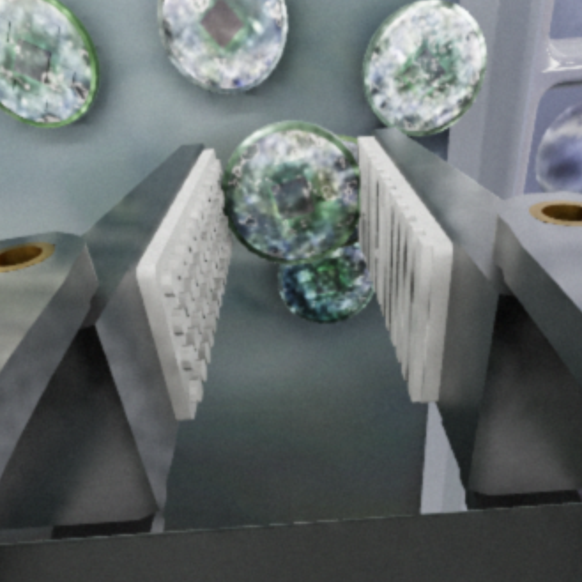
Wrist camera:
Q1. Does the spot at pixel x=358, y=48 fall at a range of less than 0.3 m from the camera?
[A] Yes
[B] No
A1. [A]

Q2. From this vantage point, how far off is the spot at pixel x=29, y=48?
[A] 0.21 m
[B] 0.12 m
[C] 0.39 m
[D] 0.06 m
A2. [B]

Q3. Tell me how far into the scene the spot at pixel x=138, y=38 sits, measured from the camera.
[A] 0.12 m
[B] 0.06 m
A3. [A]

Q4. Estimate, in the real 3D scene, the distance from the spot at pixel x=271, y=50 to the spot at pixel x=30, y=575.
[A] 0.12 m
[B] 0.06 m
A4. [A]

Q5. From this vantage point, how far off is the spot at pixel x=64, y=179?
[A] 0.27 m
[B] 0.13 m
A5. [B]

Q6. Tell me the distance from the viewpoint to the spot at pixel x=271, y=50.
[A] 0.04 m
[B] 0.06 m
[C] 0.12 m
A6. [C]

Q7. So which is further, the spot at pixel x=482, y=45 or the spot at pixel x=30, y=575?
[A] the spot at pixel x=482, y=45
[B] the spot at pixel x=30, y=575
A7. [A]

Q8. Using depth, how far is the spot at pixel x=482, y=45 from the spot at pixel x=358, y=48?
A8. 0.03 m

